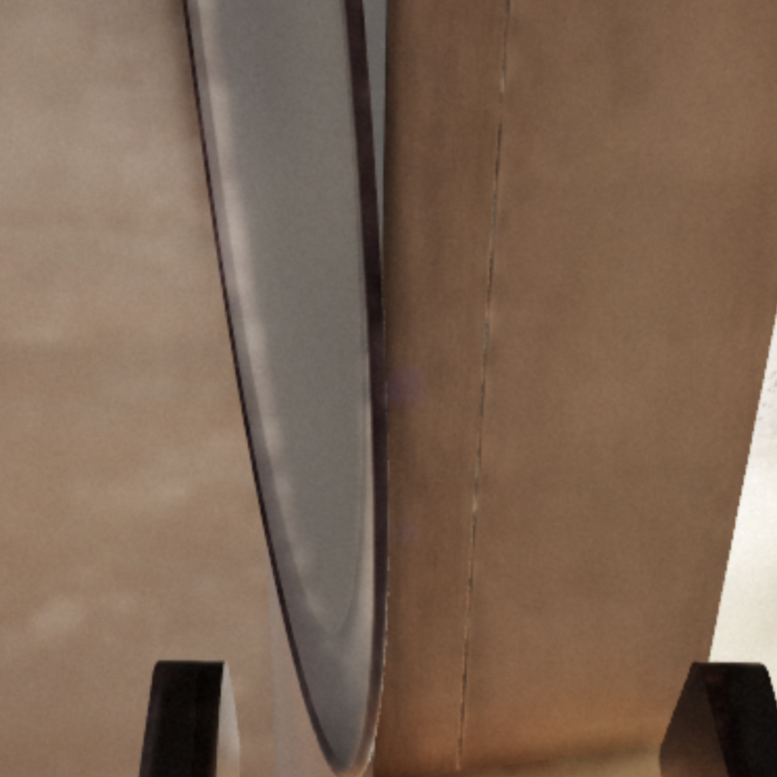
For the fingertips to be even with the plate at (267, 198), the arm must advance 119 millimeters.
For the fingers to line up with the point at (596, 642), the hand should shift 35 millimeters to the right.
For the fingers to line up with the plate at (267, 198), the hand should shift 28 millimeters to the left.
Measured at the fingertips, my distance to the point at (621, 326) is 73 millimeters.
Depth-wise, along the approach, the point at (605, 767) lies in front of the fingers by 38 millimeters.
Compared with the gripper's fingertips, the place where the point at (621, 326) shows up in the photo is higher.
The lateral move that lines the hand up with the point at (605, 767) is 39 millimeters to the right.
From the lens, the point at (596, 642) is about 197 millimeters away.
